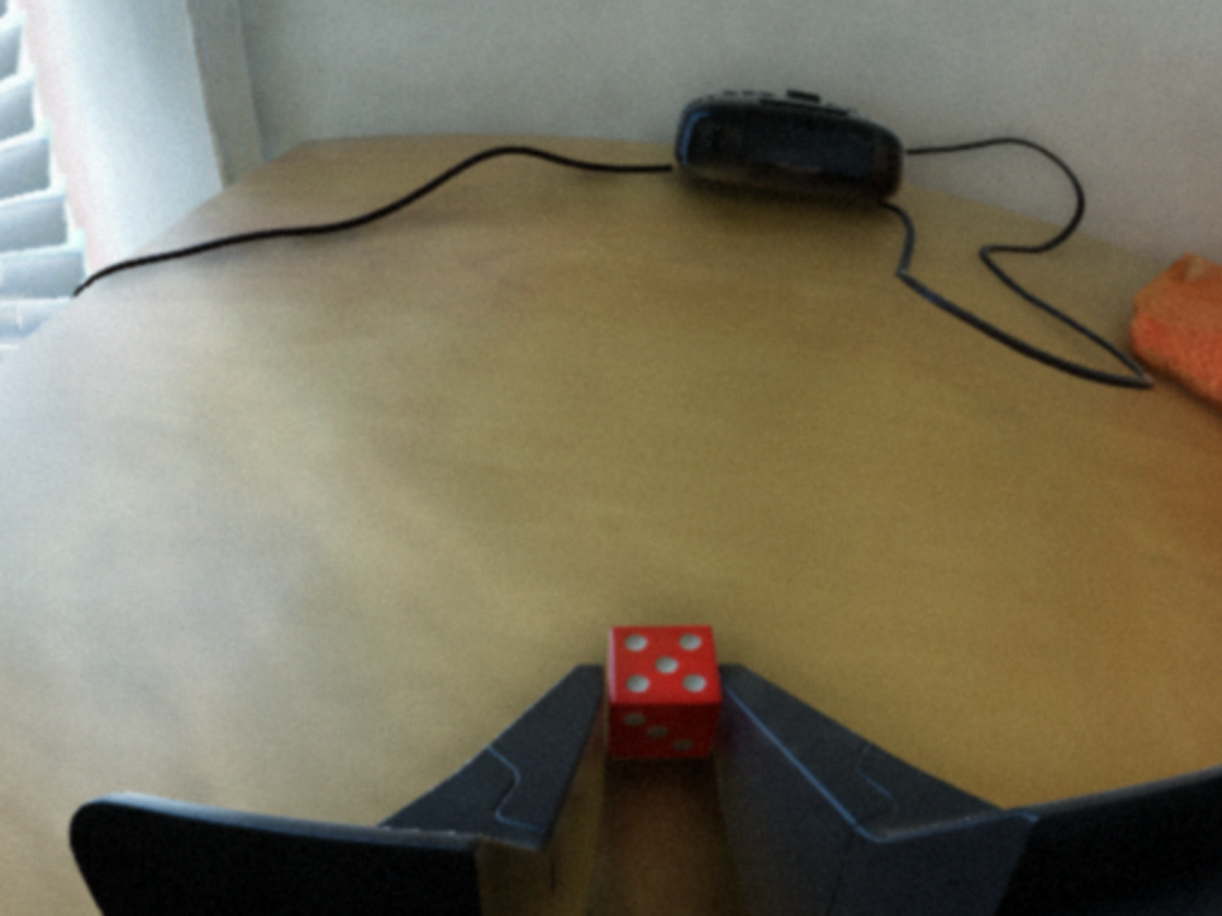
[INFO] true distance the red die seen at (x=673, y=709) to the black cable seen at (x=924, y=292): 15.4 cm
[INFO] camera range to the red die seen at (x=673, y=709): 9.4 cm
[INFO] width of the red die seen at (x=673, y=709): 1.5 cm
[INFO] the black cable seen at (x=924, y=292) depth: 18.1 cm
